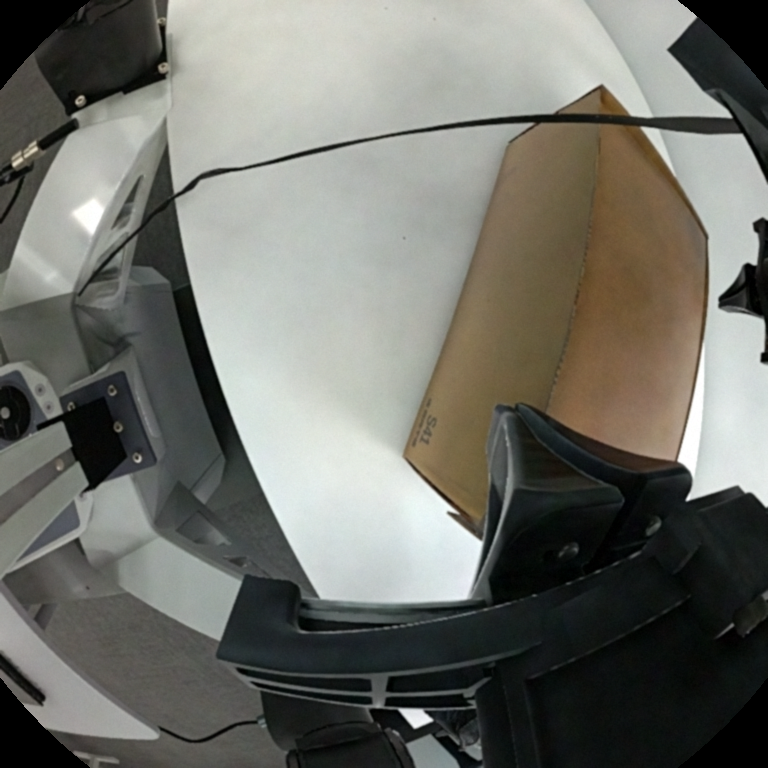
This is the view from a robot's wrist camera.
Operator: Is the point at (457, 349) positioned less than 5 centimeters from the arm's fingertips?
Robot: no
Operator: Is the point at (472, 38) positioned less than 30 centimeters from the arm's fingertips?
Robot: no
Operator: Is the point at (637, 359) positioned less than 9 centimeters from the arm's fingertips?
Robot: no
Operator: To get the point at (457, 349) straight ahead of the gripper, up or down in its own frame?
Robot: down
